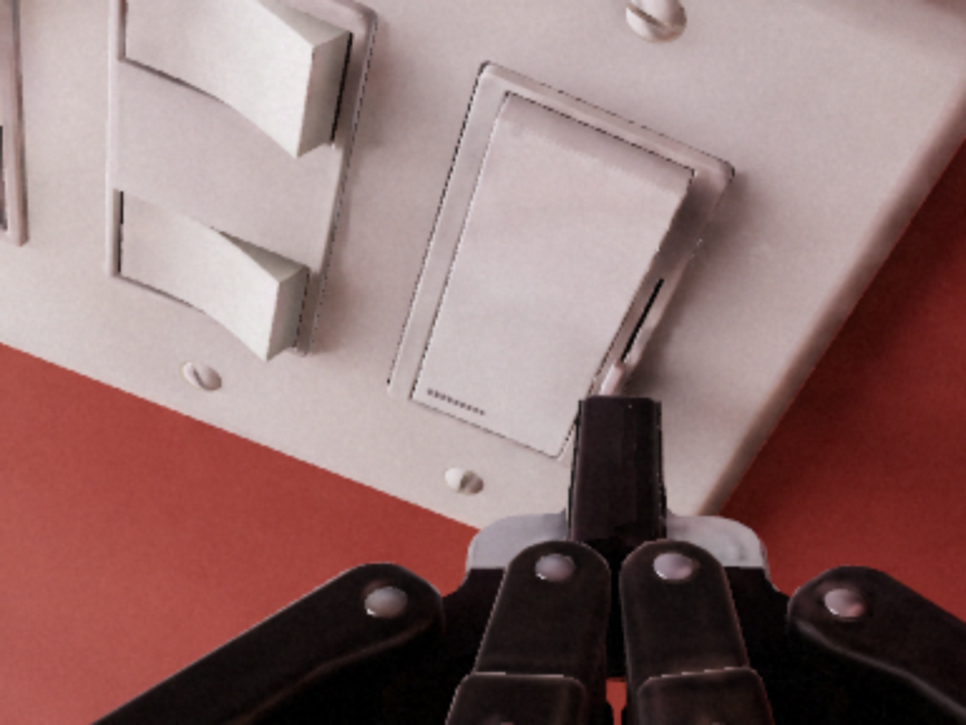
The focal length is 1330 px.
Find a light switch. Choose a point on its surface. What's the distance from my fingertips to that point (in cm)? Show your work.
Where the fingertips would meet: at (622, 451), depth ≈ 19.2 cm
Light switch: at (250, 41), depth ≈ 16.2 cm
Forward = object depth − fingertip depth = 16.2 − 19.2 = -3.0 cm
Right of the fingertips ≈ -4.5 cm
Down from the fingertips ≈ -5.2 cm
Straight-line distance = √(forward² + right² + down²) = √((-3.0)² + (-4.5)² + (-5.2)²) = 7.5 cm
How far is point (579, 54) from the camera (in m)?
0.15
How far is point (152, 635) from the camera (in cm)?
29.8
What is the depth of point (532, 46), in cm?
15.6
